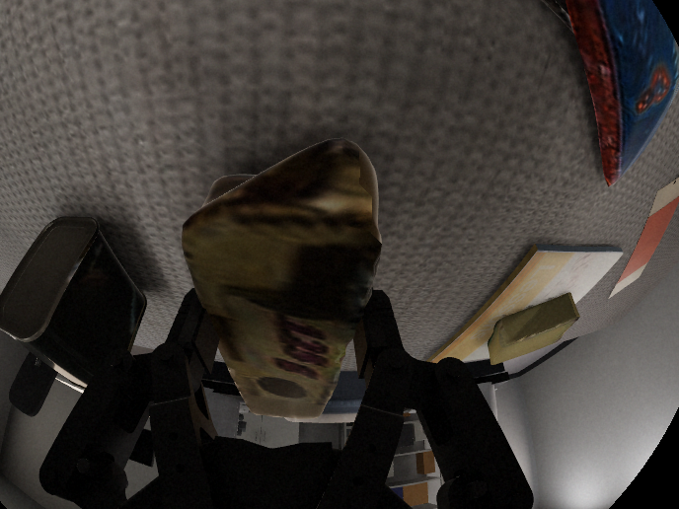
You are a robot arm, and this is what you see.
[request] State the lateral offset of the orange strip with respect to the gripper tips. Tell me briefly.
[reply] Approximately 41.1 centimeters right.
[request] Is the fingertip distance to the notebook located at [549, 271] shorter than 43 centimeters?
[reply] Yes.
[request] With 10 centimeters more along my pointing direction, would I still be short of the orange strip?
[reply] No.
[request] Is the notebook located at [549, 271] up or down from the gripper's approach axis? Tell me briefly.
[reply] Go down.
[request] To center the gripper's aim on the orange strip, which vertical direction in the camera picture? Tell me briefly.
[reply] Shift down, then it points at the orange strip.
